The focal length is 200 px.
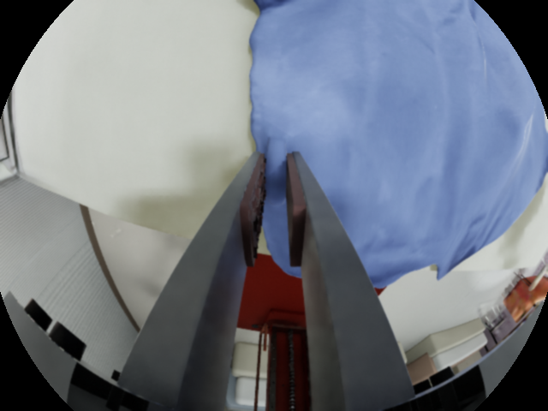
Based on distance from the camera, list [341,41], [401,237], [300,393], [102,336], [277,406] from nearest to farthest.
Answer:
[341,41] → [401,237] → [277,406] → [300,393] → [102,336]

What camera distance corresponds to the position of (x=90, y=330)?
723 mm

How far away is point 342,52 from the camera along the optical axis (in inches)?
2.98

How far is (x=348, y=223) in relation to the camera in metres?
0.12

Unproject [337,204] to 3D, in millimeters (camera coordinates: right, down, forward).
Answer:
(38, -1, 114)

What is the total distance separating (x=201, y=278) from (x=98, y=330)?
1723 millimetres

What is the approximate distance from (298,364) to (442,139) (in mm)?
699

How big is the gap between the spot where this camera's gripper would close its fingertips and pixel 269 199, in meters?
0.01

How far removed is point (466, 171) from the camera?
98 millimetres

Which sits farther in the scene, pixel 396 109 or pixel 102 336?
pixel 102 336

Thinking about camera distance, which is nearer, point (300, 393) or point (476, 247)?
point (476, 247)

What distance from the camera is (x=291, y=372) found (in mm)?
449

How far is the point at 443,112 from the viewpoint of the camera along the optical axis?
82mm

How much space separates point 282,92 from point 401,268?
16.8 cm

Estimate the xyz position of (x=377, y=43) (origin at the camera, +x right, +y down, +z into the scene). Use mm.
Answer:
(55, -86, 70)

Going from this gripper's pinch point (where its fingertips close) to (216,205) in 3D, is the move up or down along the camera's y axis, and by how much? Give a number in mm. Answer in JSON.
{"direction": "down", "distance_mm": 16}

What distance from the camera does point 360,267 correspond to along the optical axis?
2.6 cm

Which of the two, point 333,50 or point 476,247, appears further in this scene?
point 476,247

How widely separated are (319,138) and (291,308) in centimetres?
64.9

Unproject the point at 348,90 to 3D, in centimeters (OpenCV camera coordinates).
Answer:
(3.8, -5.9, 8.4)

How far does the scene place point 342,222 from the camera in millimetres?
120

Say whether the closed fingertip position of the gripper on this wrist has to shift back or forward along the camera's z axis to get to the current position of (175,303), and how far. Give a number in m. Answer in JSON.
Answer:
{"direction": "back", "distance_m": 0.075}

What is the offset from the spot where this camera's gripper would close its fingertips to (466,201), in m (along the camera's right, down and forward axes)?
(0.159, 0.013, 0.014)

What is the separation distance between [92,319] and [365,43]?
169.7 cm

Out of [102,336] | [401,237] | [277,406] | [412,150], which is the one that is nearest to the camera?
[412,150]

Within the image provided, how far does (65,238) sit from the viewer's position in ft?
1.98
